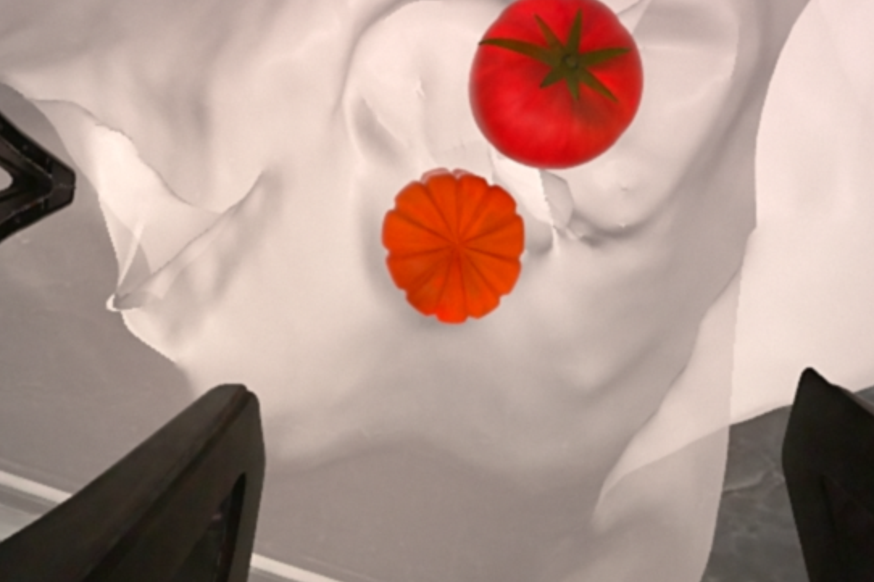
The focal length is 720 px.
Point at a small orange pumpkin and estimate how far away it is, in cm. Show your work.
Pixel: (450, 232)
Edges: (387, 212), (519, 278)
Size in the image = √((519 - 387)² + (278 - 212)²) = 148 px
Actual size ≈ 6.6 cm
Distance from the camera = focal length × actual size / size in the image = 720 × 6.6 / 148 = 32.1 cm
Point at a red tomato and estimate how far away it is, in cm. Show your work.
Pixel: (570, 44)
Edges: (496, 148), (614, 13)
Size in the image = √((614 - 496)² + (148 - 13)²) = 179 px
Actual size ≈ 7.7 cm
Distance from the camera = focal length × actual size / size in the image = 720 × 7.7 / 179 = 31.0 cm
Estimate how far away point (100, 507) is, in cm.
6.7
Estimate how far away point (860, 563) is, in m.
0.088
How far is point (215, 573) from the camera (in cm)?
8.8
